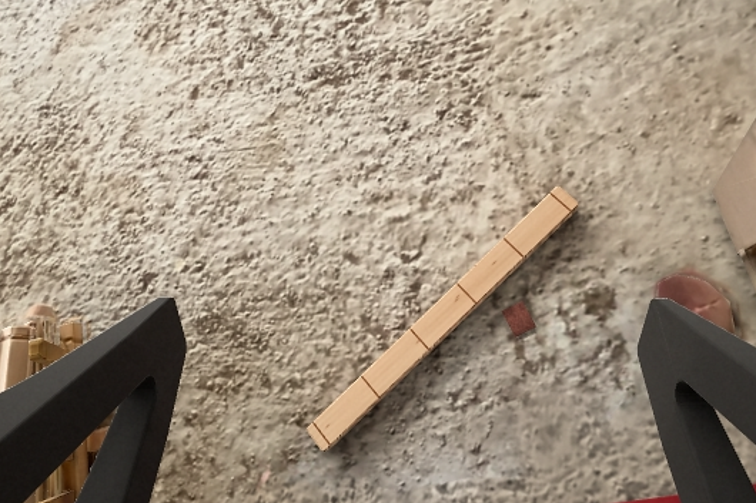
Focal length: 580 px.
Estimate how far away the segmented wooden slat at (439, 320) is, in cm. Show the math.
Actual span ~ 42.0 cm
Endpoints: (315, 441), (569, 195)
Apparent span = sqrt((569 - 315)**2 + (441 - 195)**2) = 354 px
Distance = focal length * actual span / apparent span = 580 * 42.0 / 354 = 68.8 cm
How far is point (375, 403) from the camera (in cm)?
69.3
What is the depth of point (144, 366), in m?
0.097
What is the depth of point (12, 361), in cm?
73.9
